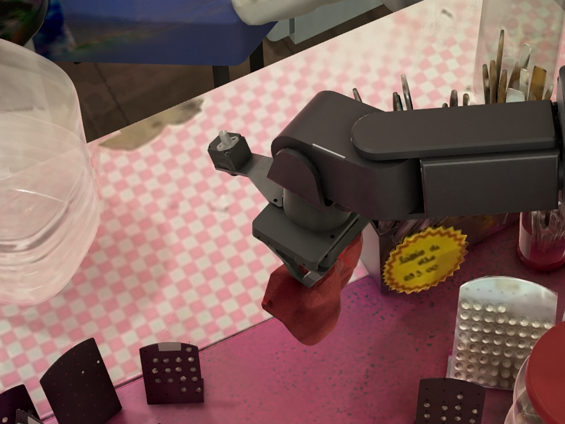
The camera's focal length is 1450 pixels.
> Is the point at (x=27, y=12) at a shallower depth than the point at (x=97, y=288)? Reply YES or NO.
NO
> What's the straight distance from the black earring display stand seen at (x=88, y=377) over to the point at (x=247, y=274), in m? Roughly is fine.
It's about 0.2 m.
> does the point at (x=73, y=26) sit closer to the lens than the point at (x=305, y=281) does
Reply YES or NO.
NO
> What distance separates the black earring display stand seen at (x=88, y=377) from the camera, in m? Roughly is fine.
1.3 m from the camera.
